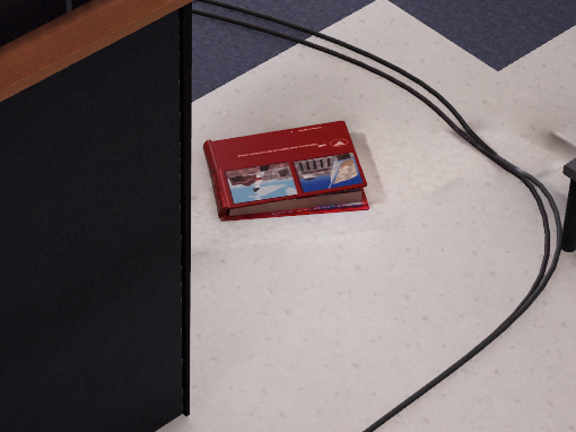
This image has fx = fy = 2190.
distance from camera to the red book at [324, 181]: 7.9 feet
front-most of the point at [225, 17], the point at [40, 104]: the point at [40, 104]
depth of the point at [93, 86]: 5.9 feet
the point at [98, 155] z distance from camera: 6.1 feet
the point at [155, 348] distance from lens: 6.8 feet
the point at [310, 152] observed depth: 8.0 feet
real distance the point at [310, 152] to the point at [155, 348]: 1.5 feet
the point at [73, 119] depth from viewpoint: 6.0 feet
